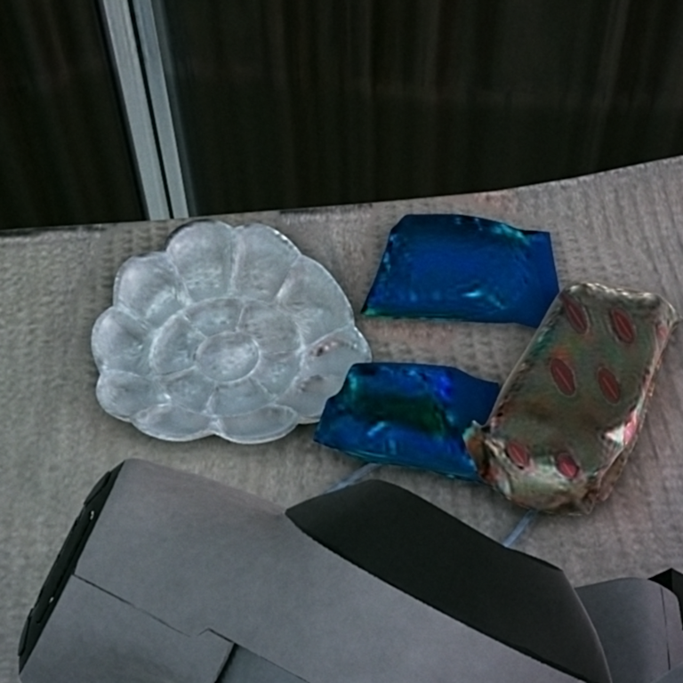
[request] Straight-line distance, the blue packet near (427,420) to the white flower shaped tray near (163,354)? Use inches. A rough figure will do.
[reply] around 7 inches
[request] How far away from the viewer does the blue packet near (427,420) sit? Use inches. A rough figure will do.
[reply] around 26 inches
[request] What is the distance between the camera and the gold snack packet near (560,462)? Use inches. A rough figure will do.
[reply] around 24 inches
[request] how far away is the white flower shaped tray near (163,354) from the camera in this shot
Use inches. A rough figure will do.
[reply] around 28 inches
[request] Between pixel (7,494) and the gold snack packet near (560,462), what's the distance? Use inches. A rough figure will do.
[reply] around 12 inches
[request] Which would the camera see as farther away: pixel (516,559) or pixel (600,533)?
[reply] pixel (600,533)
